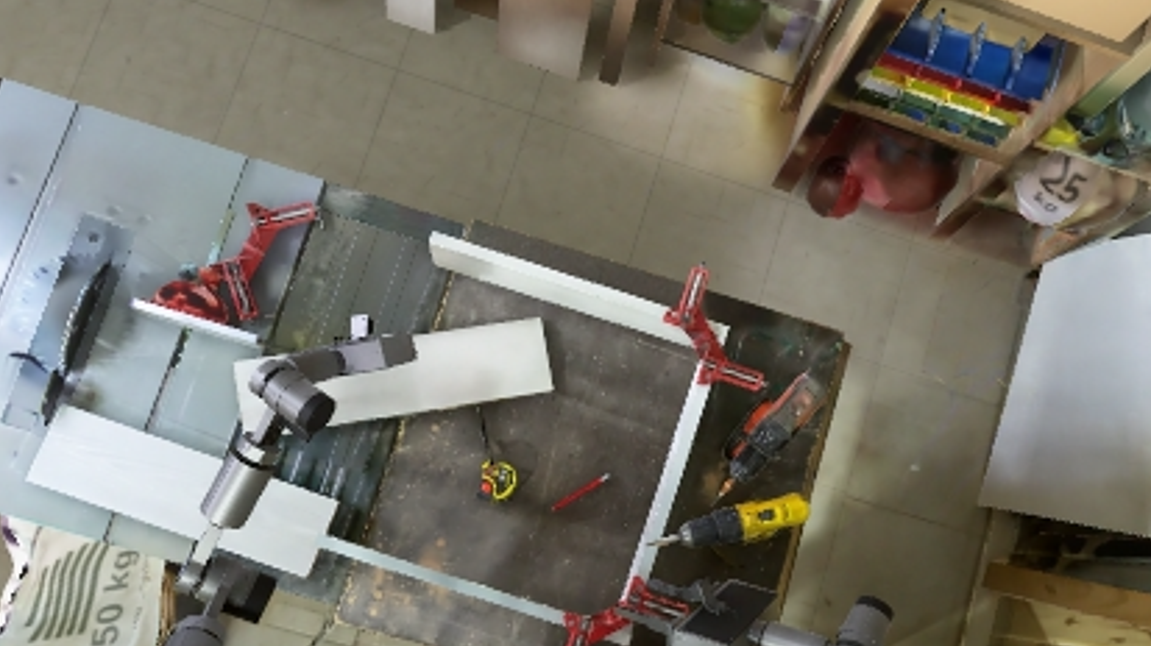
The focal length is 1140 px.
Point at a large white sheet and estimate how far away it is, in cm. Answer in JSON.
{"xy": [1135, 435], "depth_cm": 240.9}
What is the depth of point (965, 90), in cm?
227.3
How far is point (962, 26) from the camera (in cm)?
221.2
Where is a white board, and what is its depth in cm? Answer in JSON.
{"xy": [126, 452], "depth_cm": 171.9}
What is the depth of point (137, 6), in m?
2.72
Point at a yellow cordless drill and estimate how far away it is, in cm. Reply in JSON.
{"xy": [759, 527], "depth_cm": 166.8}
